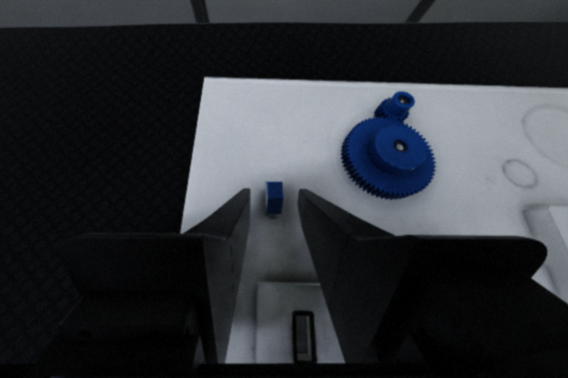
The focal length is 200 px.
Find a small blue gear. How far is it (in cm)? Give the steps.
Position in the image: (387, 105)
Edge pixels: (385, 98), (405, 118)
Apparent size = √((405 − 385)² + (118 − 98)²) = 28 px
Actual size ≈ 2.2 cm
Distance = focal length × actual size ÷ apparent size = 200 × 2.2 ÷ 28 = 15.7 cm
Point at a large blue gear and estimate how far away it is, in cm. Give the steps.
Position in the image: (365, 146)
Edge pixels: (364, 190), (411, 128)
Apparent size = √((411 − 364)² + (190 − 128)²) = 78 px
Actual size ≈ 5.3 cm
Distance = focal length × actual size ÷ apparent size = 200 × 5.3 ÷ 78 = 13.6 cm
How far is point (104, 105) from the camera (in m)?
0.172
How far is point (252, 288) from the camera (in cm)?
12.0
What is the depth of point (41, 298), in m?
0.122
